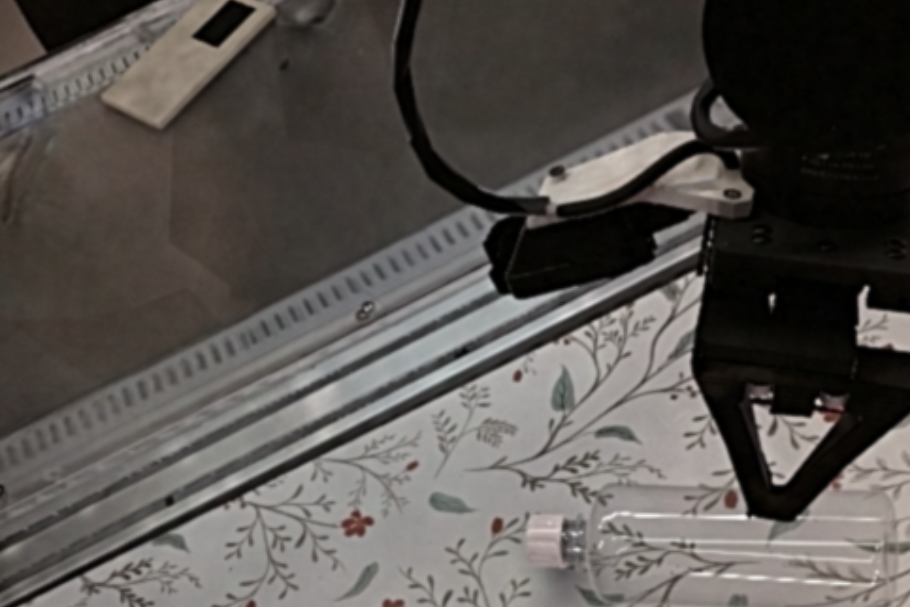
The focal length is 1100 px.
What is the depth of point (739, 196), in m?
0.340
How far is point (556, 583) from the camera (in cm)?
61.4
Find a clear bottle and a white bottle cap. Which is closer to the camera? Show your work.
Clear bottle: at (852, 579), depth ≈ 52.4 cm
White bottle cap: at (547, 536), depth ≈ 58.1 cm
Compare the depths: 52.4 < 58.1
Closer: clear bottle
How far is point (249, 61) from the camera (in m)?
0.928
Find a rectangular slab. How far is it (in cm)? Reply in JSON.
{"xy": [185, 70], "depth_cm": 92.1}
